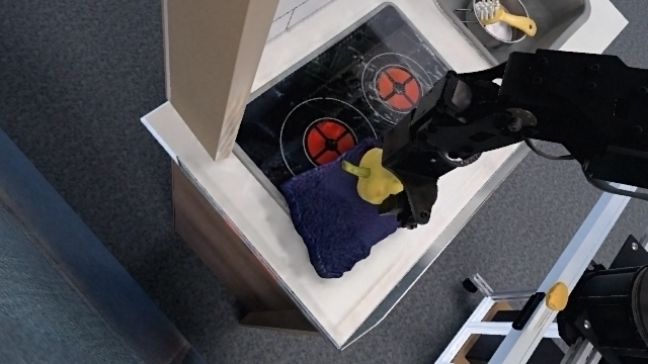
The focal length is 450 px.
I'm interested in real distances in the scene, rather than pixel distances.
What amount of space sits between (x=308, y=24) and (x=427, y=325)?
91.8cm

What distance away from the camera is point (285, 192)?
16.51 inches

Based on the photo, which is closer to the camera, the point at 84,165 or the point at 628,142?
the point at 628,142

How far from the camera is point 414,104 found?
1.666 feet

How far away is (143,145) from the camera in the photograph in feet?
3.542

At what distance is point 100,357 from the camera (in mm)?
354

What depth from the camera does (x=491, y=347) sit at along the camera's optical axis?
102.8 cm

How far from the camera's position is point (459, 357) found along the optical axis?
42.50 inches

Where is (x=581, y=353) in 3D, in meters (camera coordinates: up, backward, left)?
(-0.173, -0.449, -0.260)

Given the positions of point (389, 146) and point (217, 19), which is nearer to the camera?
point (217, 19)

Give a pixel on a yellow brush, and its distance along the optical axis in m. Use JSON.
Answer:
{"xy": [484, 14], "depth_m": 0.659}

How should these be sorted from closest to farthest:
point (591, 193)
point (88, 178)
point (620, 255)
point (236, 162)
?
point (236, 162), point (620, 255), point (88, 178), point (591, 193)

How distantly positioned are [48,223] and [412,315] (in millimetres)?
879

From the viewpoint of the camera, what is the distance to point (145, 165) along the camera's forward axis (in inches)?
42.03

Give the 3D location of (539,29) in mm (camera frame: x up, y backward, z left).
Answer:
(242, -709, -342)

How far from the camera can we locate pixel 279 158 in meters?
0.440

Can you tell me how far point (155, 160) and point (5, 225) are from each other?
688 millimetres

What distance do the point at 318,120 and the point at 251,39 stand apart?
22.8cm
